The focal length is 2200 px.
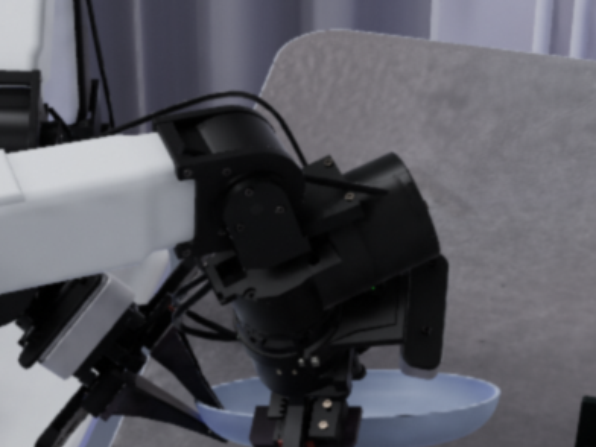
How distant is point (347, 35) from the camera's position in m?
2.037

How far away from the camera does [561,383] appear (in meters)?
1.654

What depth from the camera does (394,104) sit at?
6.394 ft

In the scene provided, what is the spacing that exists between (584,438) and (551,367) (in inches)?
5.55

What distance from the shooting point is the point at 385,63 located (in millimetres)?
2001

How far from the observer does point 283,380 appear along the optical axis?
1.224 meters

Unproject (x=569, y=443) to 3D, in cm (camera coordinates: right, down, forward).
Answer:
(19.8, 16.0, 160.2)

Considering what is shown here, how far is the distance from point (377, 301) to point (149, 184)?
175 millimetres

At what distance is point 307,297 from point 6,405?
525 millimetres

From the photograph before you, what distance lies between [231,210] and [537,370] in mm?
606

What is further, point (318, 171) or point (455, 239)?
point (455, 239)

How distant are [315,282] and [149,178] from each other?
11.6 cm

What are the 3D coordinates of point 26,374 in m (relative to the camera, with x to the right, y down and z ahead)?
(-0.204, 0.114, 1.659)

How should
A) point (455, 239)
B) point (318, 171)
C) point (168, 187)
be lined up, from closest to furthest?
1. point (168, 187)
2. point (318, 171)
3. point (455, 239)

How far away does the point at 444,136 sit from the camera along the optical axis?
6.268 ft

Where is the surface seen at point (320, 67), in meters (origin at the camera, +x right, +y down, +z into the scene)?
(0.020, -0.141, 1.995)

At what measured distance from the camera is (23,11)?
137.6cm

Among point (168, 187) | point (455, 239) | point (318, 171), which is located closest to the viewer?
point (168, 187)

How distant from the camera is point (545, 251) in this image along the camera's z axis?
1782 mm

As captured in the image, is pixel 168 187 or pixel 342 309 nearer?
pixel 168 187

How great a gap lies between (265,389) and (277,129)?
0.476 metres

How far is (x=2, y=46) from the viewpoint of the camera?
136.8cm
